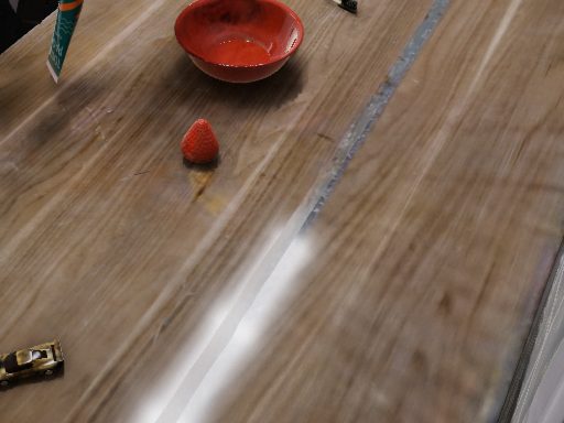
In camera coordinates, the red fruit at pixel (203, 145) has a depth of 101.9 cm.
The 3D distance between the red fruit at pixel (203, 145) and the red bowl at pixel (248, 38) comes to 24.8 cm.
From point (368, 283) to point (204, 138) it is 25.3 cm.
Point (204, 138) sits 101.6 cm from the camera.
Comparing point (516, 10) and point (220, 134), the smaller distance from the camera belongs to point (220, 134).
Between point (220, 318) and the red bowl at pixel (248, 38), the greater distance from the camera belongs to the red bowl at pixel (248, 38).
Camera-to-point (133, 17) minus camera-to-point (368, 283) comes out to 31.2 cm.
